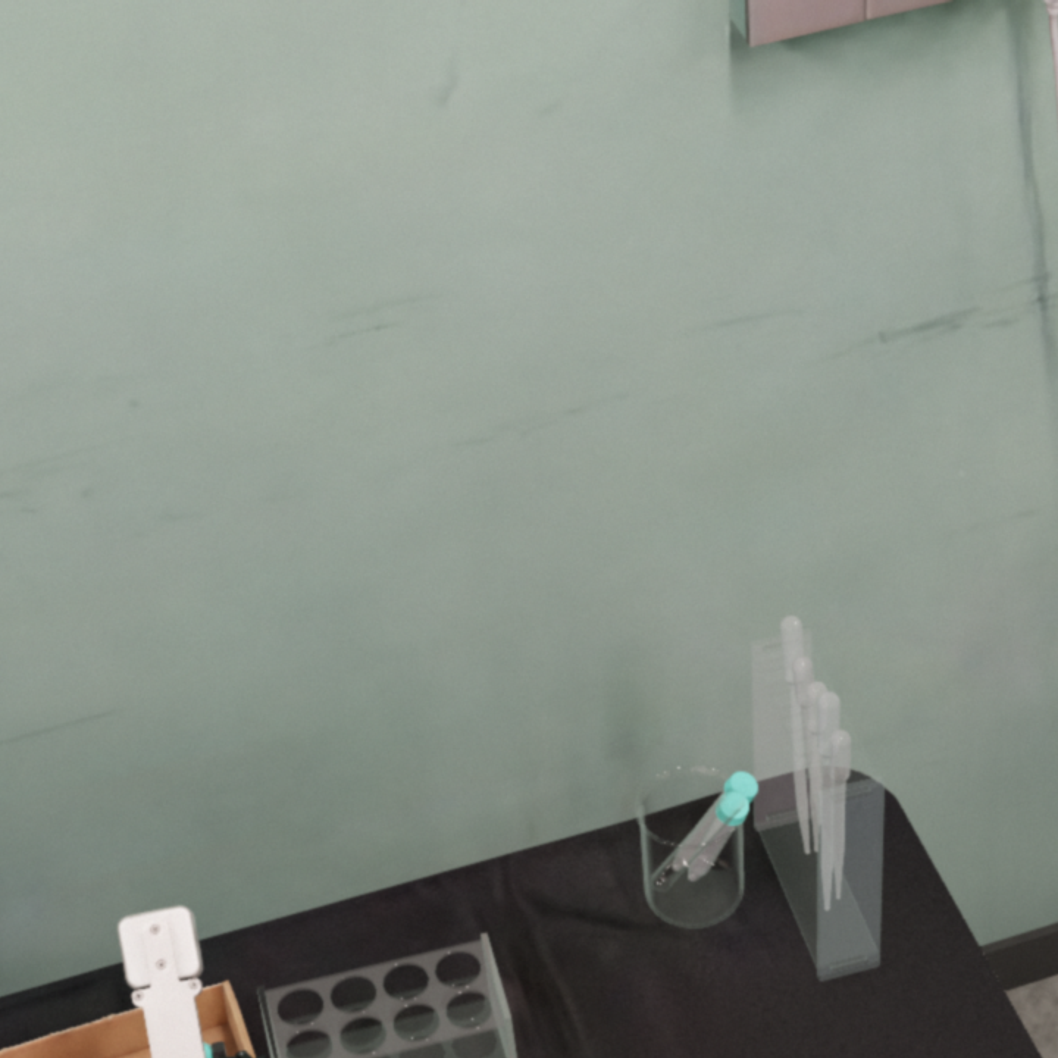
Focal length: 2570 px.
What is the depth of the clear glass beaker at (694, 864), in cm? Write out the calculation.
Real span ≈ 11.4 cm
Endpoints: (682, 765), (702, 927)
Span in pixels = √((702 - 682)² + (927 - 765)²) = 163 px
Depth = focal length × real span / span in pixels = 2570 × 11.4 / 163 = 179.7 cm
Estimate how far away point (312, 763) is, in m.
2.132
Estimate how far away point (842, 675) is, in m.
2.299
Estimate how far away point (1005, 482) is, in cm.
221.3
